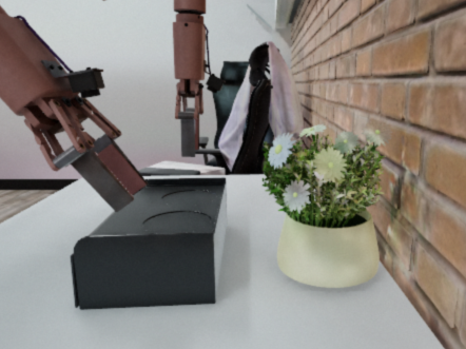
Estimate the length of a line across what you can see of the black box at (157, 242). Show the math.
Actual size ≈ 17.1 cm
Edge pixels: (75, 246), (224, 239)
Apparent size = √((224 - 75)² + (246 - 239)²) = 149 px
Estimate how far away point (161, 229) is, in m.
0.45
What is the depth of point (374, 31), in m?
0.63
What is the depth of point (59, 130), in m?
0.36
